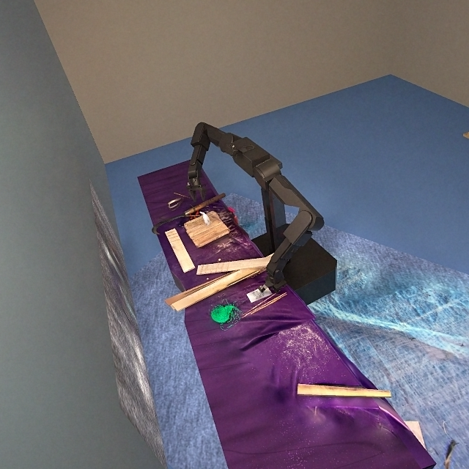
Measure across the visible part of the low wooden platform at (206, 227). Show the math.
Physical size: about 23.0 cm
Edge pixels: (189, 236), (221, 220)
Size in pixels = sqrt((221 - 189)^2 + (236 - 220)^2) = 36 px
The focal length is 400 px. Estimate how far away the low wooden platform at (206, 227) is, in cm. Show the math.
Distance from the camera = focal length * physical size / size in pixels = 400 * 23.0 / 36 = 255.6 cm
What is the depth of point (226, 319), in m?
1.991
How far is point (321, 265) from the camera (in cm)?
266.9
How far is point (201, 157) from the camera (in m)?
2.535
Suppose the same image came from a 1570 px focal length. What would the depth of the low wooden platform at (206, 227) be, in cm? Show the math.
Distance from the camera = focal length * physical size / size in pixels = 1570 * 23.0 / 36 = 1003.1 cm
